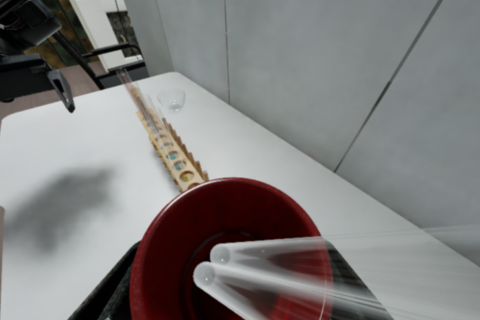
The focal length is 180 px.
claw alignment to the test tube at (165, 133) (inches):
left by 3.8 and up by 0.1
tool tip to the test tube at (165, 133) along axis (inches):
6.7
